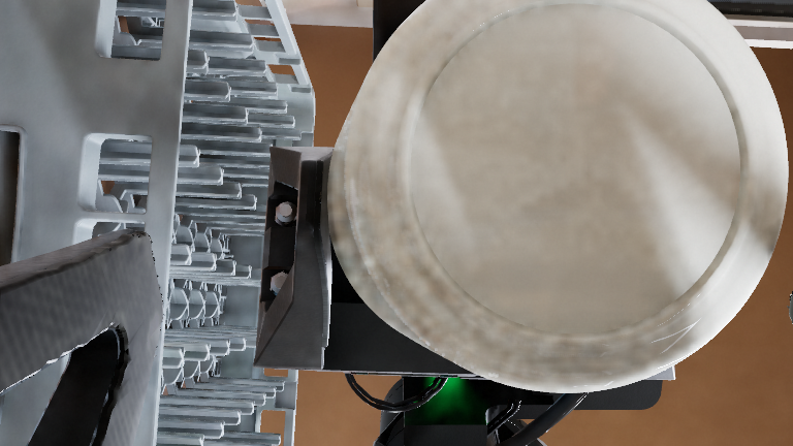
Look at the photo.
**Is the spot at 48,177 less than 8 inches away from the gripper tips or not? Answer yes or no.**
No

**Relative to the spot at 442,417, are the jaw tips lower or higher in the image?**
Higher

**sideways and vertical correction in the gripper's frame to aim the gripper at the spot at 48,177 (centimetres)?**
Left 16.3 centimetres and down 9.0 centimetres

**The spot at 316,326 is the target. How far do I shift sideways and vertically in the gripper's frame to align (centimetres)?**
Left 3.0 centimetres and down 6.3 centimetres

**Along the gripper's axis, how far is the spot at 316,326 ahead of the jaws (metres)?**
~0.064 metres

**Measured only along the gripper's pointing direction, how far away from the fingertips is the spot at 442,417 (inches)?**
~5.3 inches

